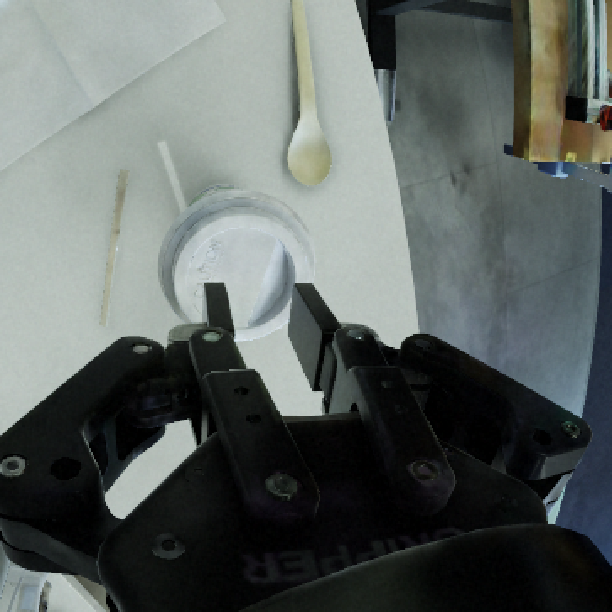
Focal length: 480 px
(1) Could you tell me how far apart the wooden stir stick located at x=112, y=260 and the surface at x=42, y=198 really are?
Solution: 8 cm
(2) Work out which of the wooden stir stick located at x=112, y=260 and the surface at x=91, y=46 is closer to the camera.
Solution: the surface at x=91, y=46
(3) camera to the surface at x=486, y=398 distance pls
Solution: 12 cm
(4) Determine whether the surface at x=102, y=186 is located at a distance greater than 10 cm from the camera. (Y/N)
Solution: Y
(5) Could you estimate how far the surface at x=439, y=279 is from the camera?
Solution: 148 cm
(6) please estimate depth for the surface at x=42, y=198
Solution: 33 cm
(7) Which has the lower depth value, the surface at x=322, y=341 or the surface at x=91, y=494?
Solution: the surface at x=91, y=494
